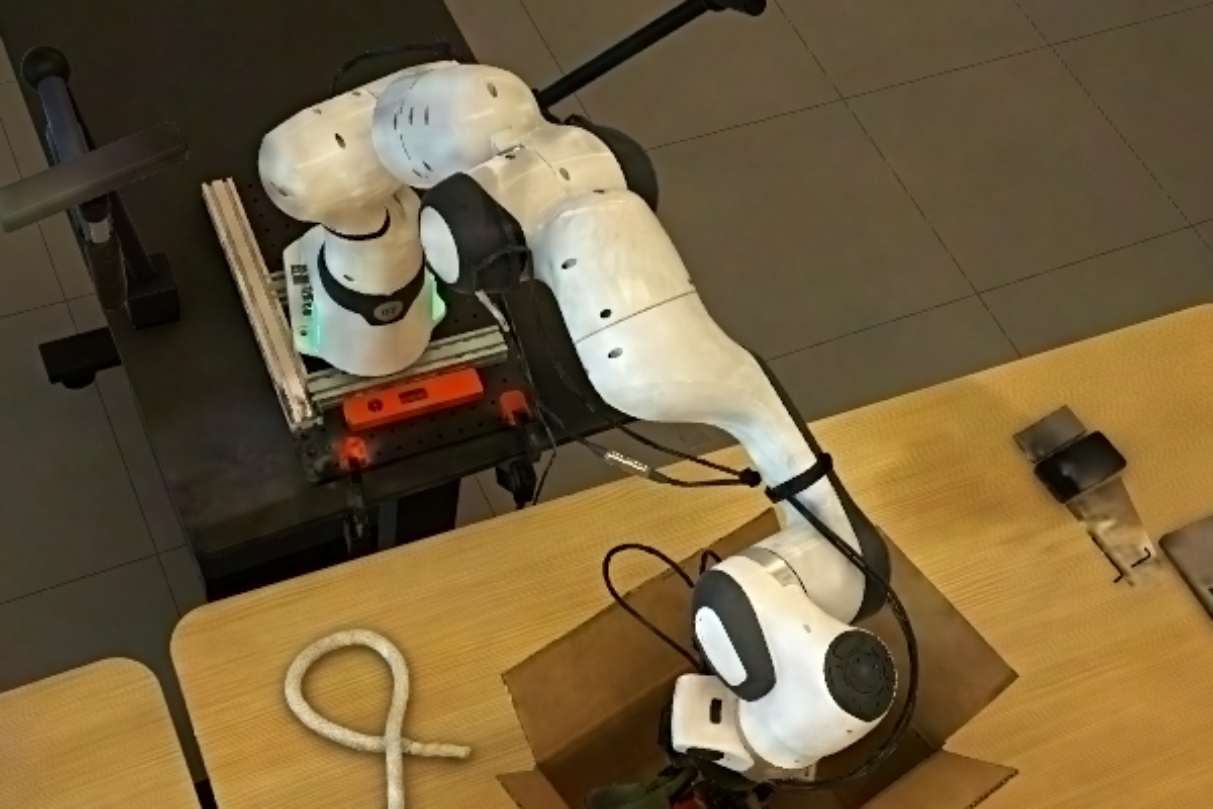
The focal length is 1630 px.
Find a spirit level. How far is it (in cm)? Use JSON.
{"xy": [411, 399], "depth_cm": 193.6}
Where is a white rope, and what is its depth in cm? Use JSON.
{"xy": [393, 656], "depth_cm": 179.7}
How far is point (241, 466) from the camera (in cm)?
188.6
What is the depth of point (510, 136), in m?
1.412
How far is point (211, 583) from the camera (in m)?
2.743
